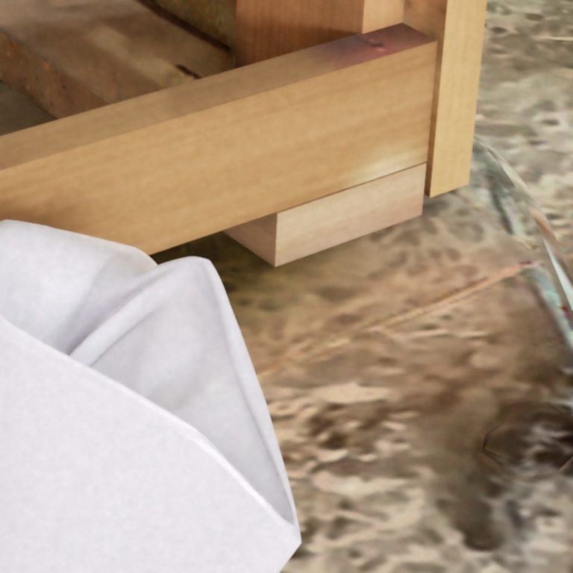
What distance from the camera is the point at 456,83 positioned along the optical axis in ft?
2.593

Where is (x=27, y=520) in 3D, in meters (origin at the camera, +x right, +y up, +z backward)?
(-0.064, -0.058, -0.516)

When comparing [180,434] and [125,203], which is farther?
[125,203]

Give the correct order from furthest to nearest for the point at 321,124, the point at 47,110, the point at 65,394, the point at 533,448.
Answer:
the point at 47,110 → the point at 321,124 → the point at 533,448 → the point at 65,394

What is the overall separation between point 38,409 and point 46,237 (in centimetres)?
12.5

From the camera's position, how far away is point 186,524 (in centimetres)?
52.1

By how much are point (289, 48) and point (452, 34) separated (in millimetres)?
74

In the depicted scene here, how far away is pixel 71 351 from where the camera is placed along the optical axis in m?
0.607

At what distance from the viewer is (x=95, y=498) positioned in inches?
20.30

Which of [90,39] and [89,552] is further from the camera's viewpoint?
[90,39]

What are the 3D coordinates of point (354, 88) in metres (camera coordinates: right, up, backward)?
(0.025, 0.073, -0.760)

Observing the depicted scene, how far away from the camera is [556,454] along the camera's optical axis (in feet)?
2.210

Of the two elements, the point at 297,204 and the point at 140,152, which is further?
the point at 297,204

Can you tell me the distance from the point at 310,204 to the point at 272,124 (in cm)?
4.2

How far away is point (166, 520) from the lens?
520mm

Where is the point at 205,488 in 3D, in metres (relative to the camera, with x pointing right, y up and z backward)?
(-0.020, -0.050, -0.516)

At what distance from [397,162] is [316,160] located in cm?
4.2

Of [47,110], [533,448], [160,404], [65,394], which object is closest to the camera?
[65,394]

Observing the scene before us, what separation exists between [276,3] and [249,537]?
344 millimetres

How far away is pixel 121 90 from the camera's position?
0.845 metres

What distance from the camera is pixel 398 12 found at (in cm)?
78.7

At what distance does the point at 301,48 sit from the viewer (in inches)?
32.01

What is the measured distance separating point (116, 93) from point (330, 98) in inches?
4.83
